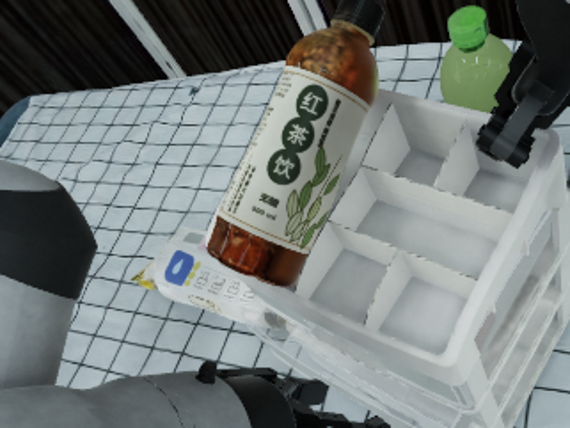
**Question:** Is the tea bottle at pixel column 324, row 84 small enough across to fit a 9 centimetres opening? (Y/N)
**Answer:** Y

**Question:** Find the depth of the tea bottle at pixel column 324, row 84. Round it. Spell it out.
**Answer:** thirty-five centimetres

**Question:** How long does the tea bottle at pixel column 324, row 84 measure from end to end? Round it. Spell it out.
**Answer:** seventeen centimetres

